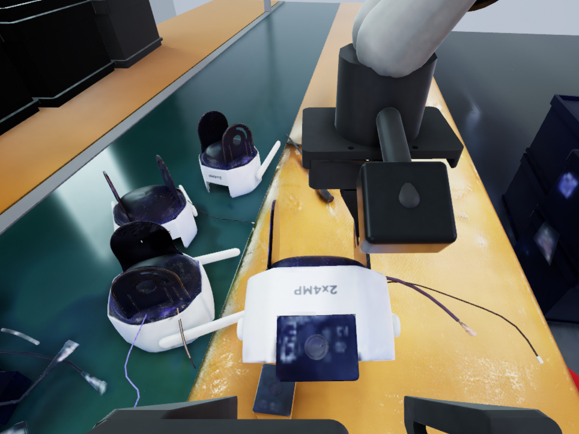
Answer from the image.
pixel (50, 385) depth estimate (millimeters)	390
distance from camera to the black module @ (313, 338) (millimeters)	199
distance from pixel (144, 246) to the black module @ (313, 338) (millimeters)	304
pixel (151, 138) depth (millimeters)	894
